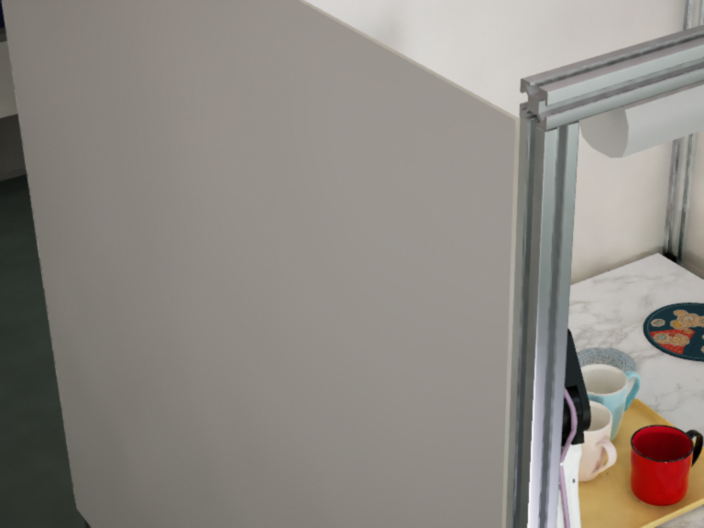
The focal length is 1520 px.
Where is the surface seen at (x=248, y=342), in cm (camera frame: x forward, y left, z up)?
(159.1, 10.8, -8.2)

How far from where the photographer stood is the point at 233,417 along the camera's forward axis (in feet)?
5.55

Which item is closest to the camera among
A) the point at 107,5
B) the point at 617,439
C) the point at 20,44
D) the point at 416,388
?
the point at 416,388

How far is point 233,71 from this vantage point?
1432 mm

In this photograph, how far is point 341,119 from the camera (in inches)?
50.44

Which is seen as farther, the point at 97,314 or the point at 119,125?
the point at 97,314

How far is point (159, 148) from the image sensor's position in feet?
5.39

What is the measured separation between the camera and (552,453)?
3.944 ft

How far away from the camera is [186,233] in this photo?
5.411ft

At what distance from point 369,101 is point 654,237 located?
1.72 meters

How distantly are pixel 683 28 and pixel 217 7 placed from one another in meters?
1.44

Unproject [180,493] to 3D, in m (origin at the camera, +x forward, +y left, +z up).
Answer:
(1.923, 0.217, -0.290)

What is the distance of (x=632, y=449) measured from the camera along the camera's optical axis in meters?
2.19

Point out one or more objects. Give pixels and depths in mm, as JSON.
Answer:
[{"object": "red cup", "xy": [658, 454], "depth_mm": 2251}]

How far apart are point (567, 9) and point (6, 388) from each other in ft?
6.61

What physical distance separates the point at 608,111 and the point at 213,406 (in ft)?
2.52

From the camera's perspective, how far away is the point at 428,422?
130.7cm

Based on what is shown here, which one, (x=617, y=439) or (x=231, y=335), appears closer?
(x=231, y=335)
